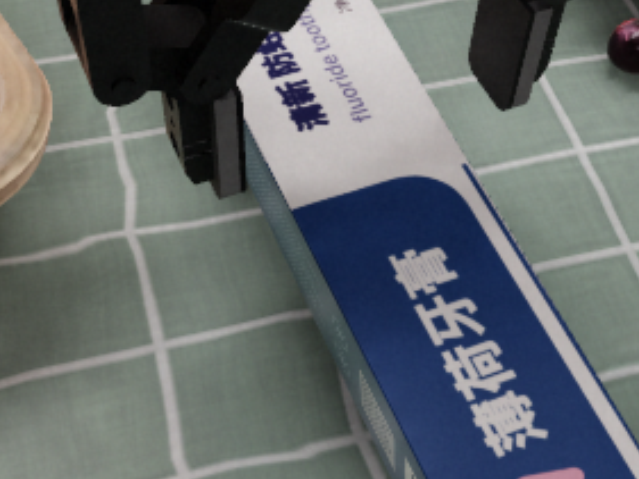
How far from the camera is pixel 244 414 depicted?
291mm

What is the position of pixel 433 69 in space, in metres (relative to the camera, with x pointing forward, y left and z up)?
(0.367, -0.038, 0.058)

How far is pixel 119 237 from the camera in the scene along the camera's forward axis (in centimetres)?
32.4

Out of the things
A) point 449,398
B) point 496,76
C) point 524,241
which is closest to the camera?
point 449,398

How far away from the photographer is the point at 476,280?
268mm

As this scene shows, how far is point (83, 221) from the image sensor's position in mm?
327

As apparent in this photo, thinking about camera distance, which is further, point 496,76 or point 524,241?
point 524,241

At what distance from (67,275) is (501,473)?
0.141m

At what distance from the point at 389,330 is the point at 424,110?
72 mm

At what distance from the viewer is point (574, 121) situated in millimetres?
355

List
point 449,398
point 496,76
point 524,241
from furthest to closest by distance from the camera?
point 524,241
point 496,76
point 449,398

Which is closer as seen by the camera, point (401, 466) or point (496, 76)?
point (401, 466)

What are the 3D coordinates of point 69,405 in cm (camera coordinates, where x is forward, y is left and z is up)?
(29.1, 6.4, -4.3)

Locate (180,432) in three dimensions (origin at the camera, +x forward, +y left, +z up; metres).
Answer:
(0.288, 0.035, -0.050)

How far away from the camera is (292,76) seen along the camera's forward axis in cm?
30.6

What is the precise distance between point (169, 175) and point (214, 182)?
7.2 centimetres

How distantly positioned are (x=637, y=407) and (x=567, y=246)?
5.5cm

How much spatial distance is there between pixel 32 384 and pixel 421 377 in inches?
4.24

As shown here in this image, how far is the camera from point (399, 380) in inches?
9.83

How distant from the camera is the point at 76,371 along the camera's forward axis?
0.297 meters

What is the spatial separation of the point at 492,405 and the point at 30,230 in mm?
150

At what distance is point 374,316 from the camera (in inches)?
10.23
